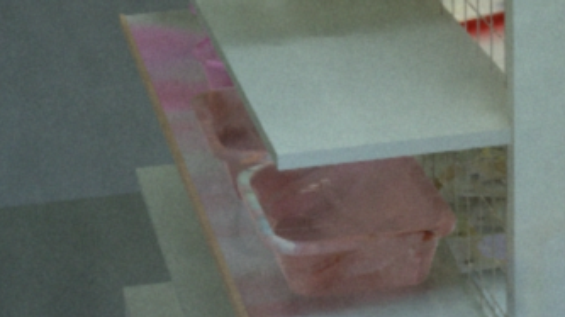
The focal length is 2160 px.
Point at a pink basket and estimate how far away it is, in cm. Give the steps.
Pixel: (399, 214)
Opposite edges: (258, 231), (456, 221)
Span in pixels = √((456 - 258)² + (231 - 221)²) = 198 px
Real span ≈ 27.7 cm
Distance = focal length × real span / span in pixels = 2160 × 27.7 / 198 = 302.2 cm
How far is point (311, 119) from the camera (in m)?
2.654
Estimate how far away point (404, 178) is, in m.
3.234
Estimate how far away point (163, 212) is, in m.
4.231
